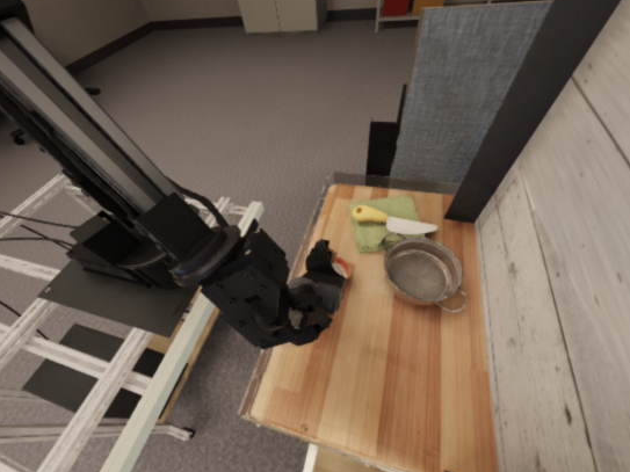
[request] Find the distance between the knife near (421, 229) and the camera. In metres, please. Roughly is fine. Just the number.
[reply] 0.39
[request] Checking: how far is the silver metal pot near (422, 269) from my camera right now in metres? Roughly is fine. Just the number.
[reply] 0.36
[request] Quick one: depth of the spot at (439, 274) in metres? Roughly is fine. Just the number.
[reply] 0.35
[request] Which of the spot at (297, 147) and the spot at (428, 171) is at the front, depth-wise?
[reply] spot at (428, 171)
[request] Quick one: depth of the spot at (214, 336) in metres? Roughly is fine. Just the number.
[reply] 0.93
[request] I need to know: is the spot at (190, 389) nearer the camera than the spot at (301, 408) is? (yes/no)
[reply] no
[request] Please tell me the depth of the spot at (259, 414) as seen from the camera. In metres, please. Roughly is fine. Just the number.
[reply] 0.27
[request] Straight-line distance, the knife near (421, 229) to the silver metal pot near (422, 269) in metres? Roughly is fine. Just the number.
[reply] 0.07
